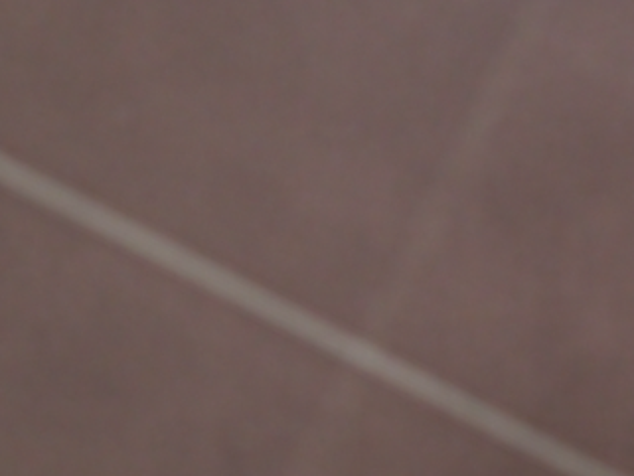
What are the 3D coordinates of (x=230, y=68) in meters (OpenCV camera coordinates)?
(-0.023, -0.045, 0.275)

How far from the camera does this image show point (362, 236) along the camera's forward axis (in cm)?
27.3

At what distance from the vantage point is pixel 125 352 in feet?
0.859

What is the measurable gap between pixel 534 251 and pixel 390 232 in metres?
0.041

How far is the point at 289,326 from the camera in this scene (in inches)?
10.54

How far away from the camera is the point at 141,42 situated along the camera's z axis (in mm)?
273

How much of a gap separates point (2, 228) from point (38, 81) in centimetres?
3.9

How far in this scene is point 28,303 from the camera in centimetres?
26.1

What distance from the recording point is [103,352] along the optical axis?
10.29 inches

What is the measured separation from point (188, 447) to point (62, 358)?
3.9cm

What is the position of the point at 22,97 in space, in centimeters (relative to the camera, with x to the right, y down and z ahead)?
(-7.6, -3.6, 26.8)

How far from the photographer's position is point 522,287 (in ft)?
0.907

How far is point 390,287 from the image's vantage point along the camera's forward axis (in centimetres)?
27.2

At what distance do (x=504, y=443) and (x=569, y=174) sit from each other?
0.251 ft

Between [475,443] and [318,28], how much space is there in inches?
4.71

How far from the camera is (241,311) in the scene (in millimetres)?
267

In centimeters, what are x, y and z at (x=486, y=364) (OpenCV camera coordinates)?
(4.6, 3.4, 27.2)
